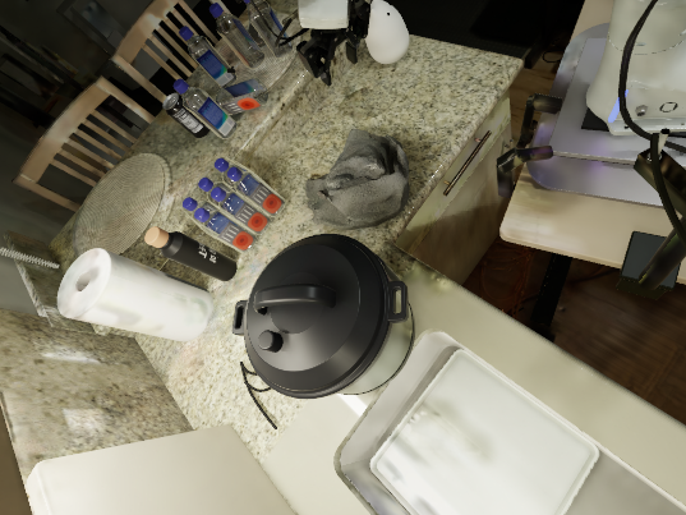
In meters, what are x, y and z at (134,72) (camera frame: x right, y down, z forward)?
(-0.766, -0.692, 1.425)

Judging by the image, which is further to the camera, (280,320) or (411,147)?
(411,147)

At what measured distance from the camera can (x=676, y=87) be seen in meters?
0.53

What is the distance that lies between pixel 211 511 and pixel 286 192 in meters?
0.74

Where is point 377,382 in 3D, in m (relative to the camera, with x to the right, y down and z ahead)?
(0.067, 0.230, 0.671)

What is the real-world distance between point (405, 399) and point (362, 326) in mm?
445

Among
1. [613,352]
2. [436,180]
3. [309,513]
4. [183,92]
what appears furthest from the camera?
[613,352]

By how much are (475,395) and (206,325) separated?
0.69 m

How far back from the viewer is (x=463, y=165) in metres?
0.93

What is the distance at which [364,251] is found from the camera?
61.7cm

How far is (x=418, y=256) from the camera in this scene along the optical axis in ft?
3.47

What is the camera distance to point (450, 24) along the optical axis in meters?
2.18

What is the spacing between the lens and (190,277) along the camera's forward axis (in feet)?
3.56

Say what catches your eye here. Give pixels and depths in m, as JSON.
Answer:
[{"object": "white tray", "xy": [478, 487], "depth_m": 0.736}, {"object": "gray towel", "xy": [372, 170], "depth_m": 0.813}, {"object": "clear water bottle", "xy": [243, 50], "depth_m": 1.055}]

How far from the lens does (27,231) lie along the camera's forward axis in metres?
1.32

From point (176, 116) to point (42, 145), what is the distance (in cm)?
66.7

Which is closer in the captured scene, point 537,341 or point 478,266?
point 537,341

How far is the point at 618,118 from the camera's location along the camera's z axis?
2.031 ft
